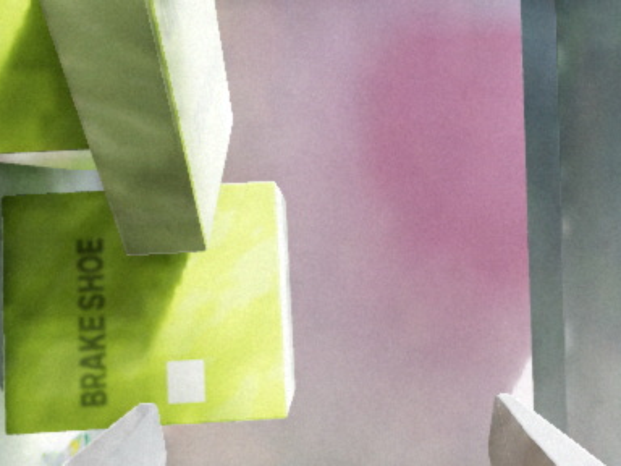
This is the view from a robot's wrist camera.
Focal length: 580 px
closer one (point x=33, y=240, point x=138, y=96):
Point x=138, y=96
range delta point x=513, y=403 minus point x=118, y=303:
-7.8 inches
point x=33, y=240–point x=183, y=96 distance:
5.1 inches
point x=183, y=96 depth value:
8.9 inches
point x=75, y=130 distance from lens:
10.1 inches
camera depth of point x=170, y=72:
8.2 inches
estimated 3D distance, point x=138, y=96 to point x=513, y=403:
6.6 inches
